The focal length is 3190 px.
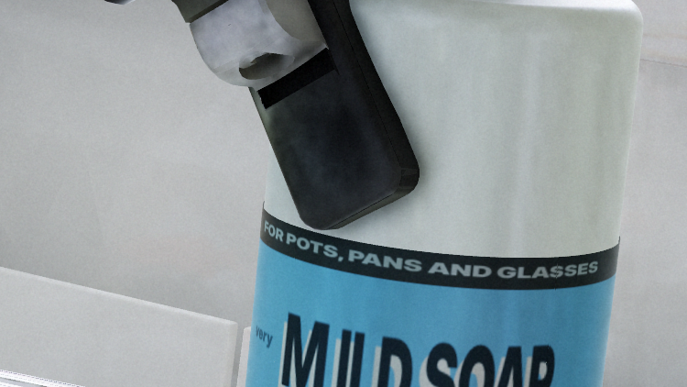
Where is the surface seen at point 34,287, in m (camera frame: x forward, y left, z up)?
(2.138, 0.207, -0.063)

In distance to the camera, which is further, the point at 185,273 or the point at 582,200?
the point at 185,273

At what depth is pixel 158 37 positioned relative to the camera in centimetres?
208.7

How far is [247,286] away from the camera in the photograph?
2.061m

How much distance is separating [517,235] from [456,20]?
3.7 centimetres

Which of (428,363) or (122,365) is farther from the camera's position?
(122,365)

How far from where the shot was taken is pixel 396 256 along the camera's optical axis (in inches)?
20.40

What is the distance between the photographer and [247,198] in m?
2.058

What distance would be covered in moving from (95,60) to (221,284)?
17.5 centimetres

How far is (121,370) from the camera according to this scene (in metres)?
2.105

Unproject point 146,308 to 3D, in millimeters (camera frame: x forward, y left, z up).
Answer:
(2091, 130, -75)

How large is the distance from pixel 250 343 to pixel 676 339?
1373mm

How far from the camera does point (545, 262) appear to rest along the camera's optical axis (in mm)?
522

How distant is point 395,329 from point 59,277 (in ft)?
5.359

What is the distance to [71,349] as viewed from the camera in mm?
2125

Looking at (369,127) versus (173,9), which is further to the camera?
(173,9)

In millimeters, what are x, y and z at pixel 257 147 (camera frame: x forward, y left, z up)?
(2051, 55, 30)

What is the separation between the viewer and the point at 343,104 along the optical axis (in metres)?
0.512

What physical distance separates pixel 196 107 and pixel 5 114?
156 mm

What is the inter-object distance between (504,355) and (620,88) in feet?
0.159

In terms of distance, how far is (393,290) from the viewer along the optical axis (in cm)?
51.9
